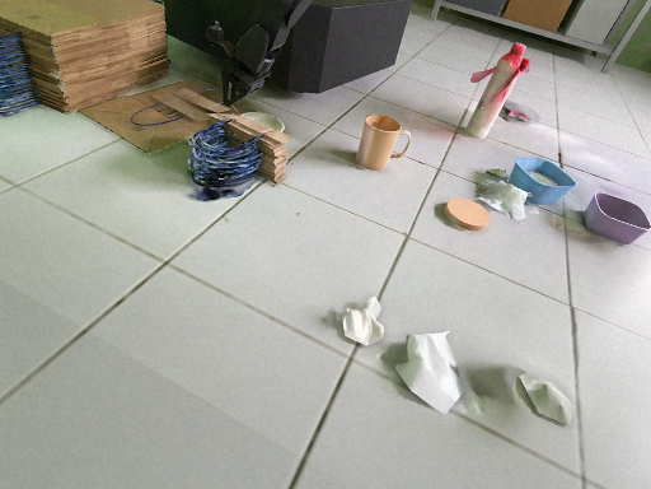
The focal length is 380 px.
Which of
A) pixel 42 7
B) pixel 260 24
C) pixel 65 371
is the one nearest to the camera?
pixel 65 371

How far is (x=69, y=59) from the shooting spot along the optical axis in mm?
776

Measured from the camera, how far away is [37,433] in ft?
1.258

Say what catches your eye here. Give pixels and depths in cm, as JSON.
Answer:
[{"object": "orange round lid", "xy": [477, 217], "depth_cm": 79.0}, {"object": "large paper scrap", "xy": [424, 375], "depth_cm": 49.2}, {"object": "brown paper bag", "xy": [163, 133], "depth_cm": 82.9}, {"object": "white tube", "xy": [505, 78], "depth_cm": 101.0}]

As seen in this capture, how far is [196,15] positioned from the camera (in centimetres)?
108.3

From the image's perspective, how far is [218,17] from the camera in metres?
1.042

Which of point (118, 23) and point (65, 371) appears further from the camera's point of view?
point (118, 23)

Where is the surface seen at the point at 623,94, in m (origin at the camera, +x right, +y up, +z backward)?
(1.433, 0.718, -1.832)

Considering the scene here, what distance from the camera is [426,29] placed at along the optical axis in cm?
210.1

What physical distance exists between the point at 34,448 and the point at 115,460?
77mm

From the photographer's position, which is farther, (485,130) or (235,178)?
(485,130)

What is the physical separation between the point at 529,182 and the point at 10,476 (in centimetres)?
99.5

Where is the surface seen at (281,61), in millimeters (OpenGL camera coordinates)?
(-115, 477, -996)

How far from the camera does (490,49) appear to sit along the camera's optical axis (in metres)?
2.038

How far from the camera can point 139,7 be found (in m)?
0.910

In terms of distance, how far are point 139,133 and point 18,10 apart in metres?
0.326

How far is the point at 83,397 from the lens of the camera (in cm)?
41.5

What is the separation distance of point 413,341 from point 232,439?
0.258 metres
